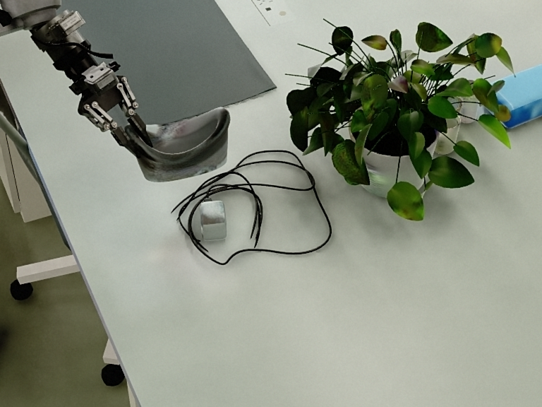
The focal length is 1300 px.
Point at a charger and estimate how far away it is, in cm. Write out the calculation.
Pixel: (212, 230)
Edges: (211, 201), (214, 240)
Span in the image = sqrt((214 - 211)^2 + (240 - 201)^2) = 39 px
Actual span ≈ 6.9 cm
Distance = focal length * actual span / span in the image = 1300 * 6.9 / 39 = 230.0 cm
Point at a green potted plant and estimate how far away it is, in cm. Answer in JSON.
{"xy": [380, 161], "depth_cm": 228.1}
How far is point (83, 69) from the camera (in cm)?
204.5
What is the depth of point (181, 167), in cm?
210.2
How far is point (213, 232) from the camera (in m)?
2.27
